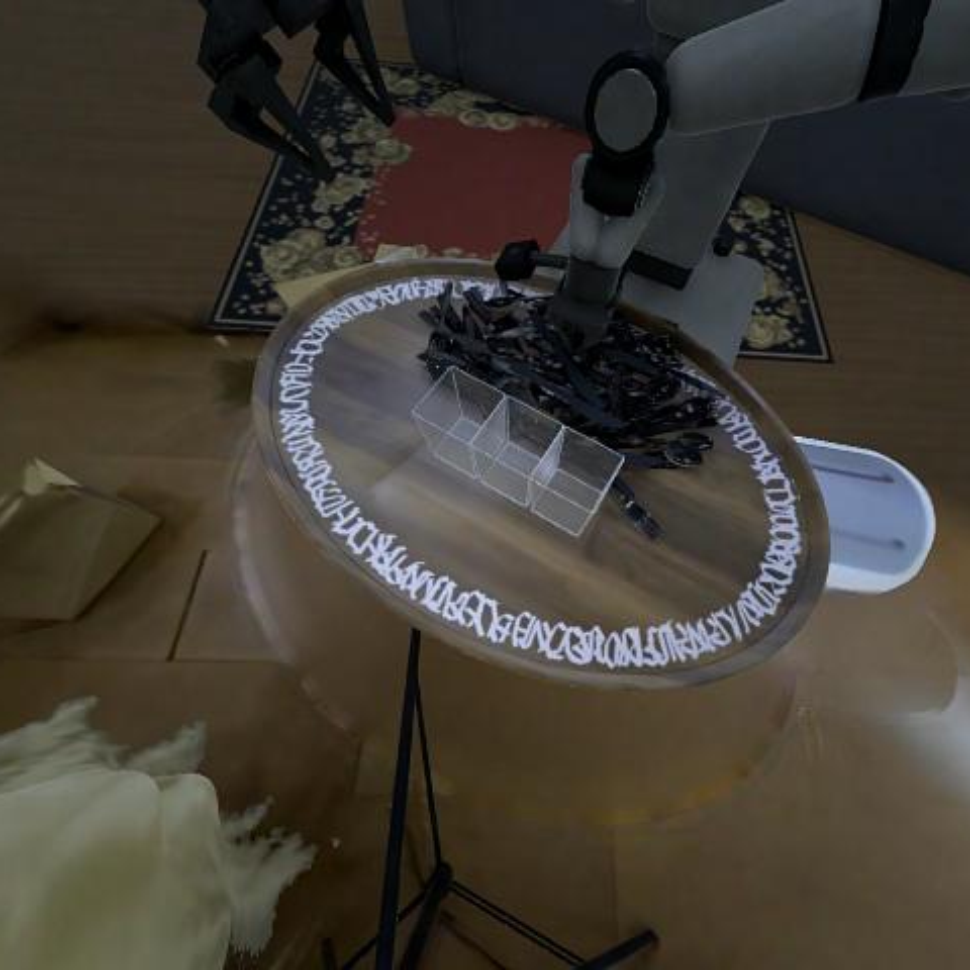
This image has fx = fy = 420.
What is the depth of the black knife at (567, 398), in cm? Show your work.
Physical size ≈ 16.6 cm
Endpoints: (509, 366), (620, 428)
Apparent size = √((620 − 509)² + (428 − 366)²) = 127 px
Depth = focal length × physical size / apparent size = 420 × 16.6 / 127 = 54.9 cm
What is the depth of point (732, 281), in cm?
91.2
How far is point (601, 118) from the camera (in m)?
0.313
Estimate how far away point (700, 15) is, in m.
0.440
